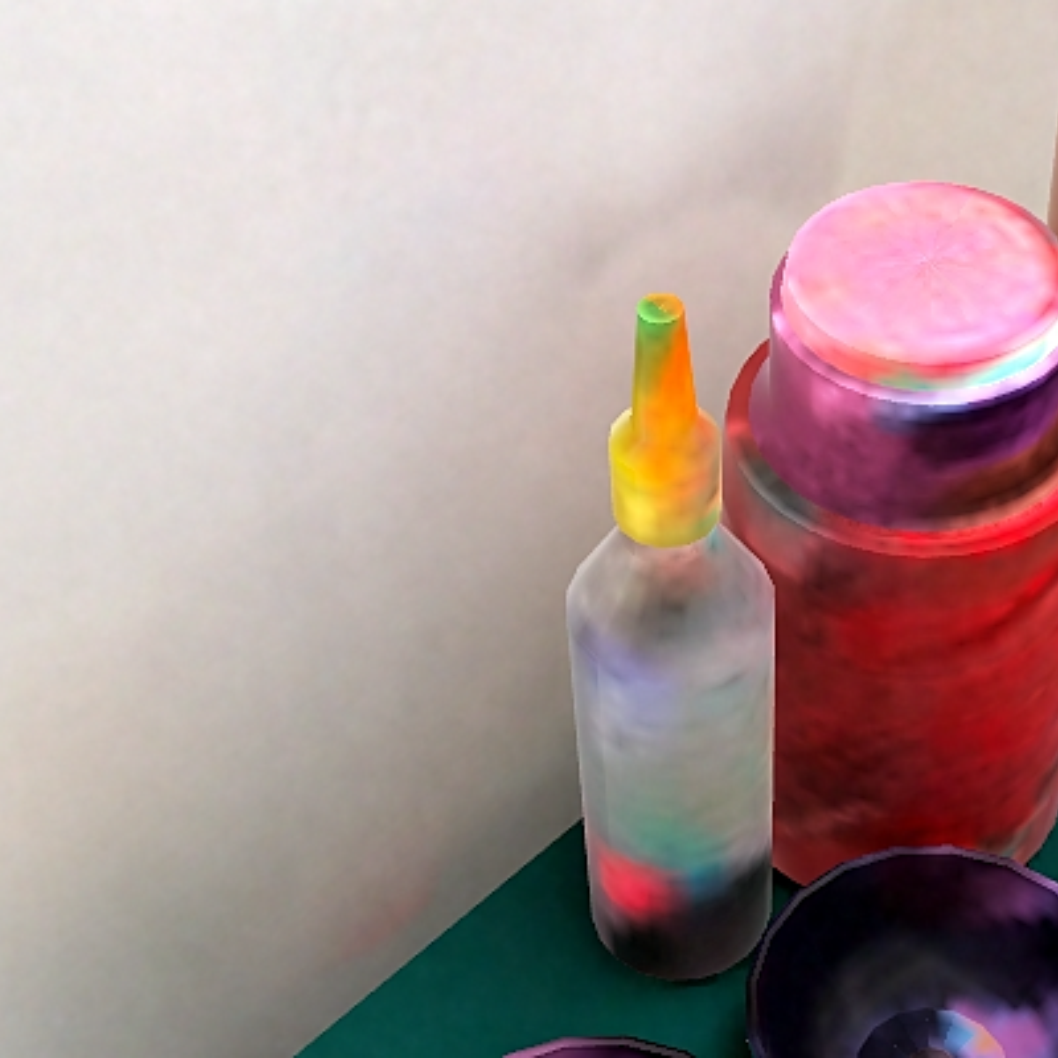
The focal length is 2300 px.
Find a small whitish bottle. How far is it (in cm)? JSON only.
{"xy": [673, 641], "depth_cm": 42.1}
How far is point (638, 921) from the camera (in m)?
0.483
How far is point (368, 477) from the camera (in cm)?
45.5
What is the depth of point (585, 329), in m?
0.484
